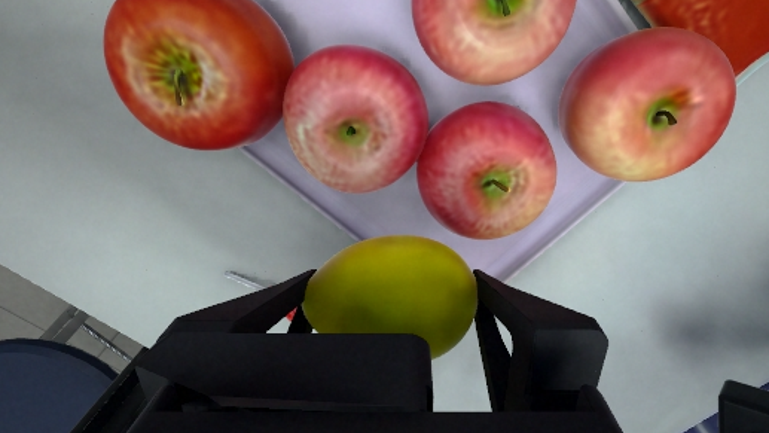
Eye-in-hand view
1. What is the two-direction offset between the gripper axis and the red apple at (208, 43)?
8.1 cm to the left, 10.2 cm up
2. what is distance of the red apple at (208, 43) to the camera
16.7 cm
